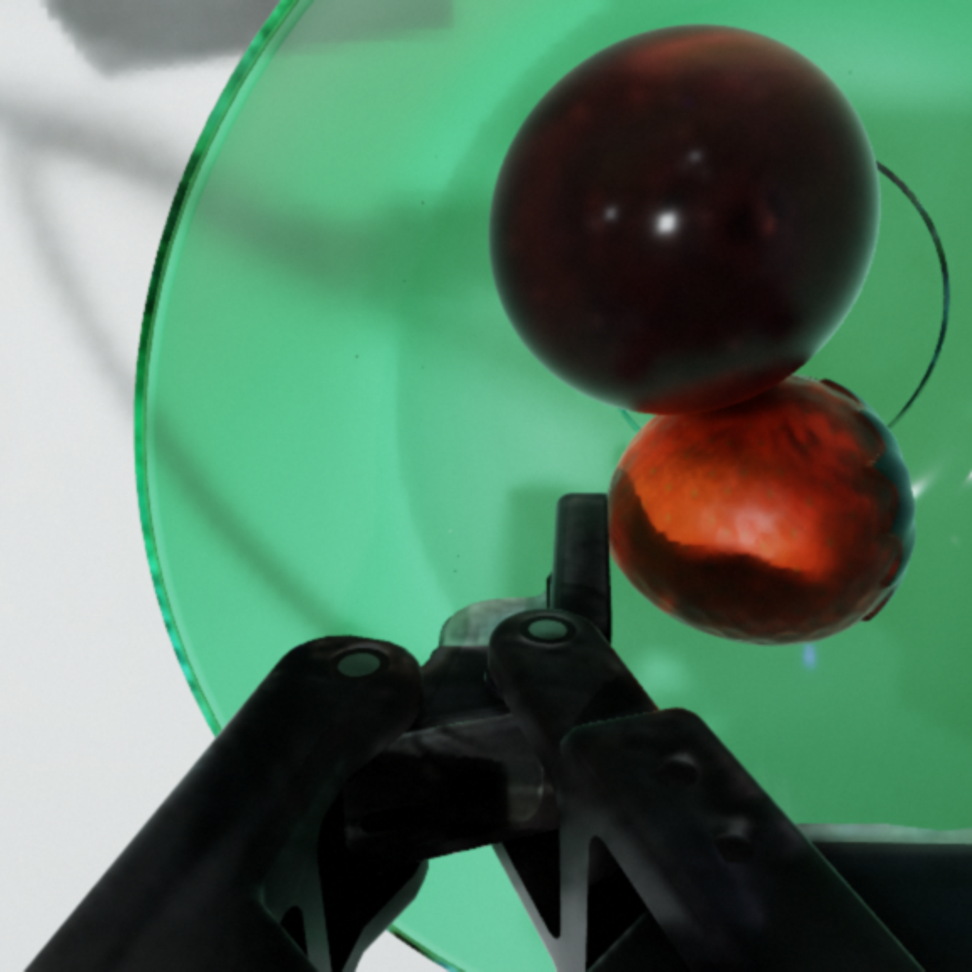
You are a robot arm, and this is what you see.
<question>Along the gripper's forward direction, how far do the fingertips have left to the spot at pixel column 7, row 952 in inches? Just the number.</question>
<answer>1.7</answer>
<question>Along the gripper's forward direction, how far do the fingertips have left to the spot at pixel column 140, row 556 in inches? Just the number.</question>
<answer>1.7</answer>
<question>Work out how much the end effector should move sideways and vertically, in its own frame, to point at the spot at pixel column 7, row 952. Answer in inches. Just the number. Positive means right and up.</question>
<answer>(-6.0, -4.7)</answer>
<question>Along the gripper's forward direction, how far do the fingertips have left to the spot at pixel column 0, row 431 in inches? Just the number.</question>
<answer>1.7</answer>
